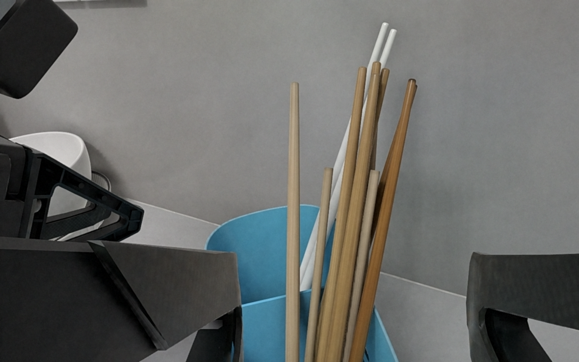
how far is the plain thin chopstick at (312,336) off the gripper line vertically in the hand cam down by 9.0 cm
Relative to the claw's center line in the wrist camera, how far up or down is the brown chopstick at (359,355)? down by 9.1 cm
how far from the pale chopstick at (291,252) are the gripper tips right now around 15.3 cm
